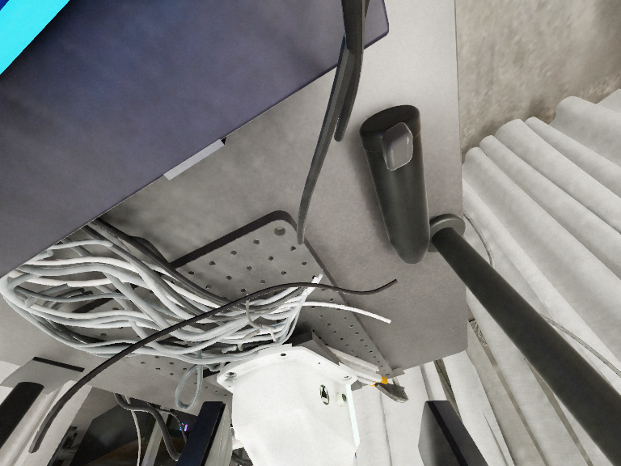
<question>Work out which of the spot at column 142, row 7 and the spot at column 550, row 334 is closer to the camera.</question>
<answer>the spot at column 142, row 7</answer>
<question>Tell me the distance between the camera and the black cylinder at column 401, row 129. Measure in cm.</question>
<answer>Looks like 13.4 cm.</answer>
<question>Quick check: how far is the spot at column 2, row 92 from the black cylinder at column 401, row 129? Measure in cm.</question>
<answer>~16.2 cm</answer>
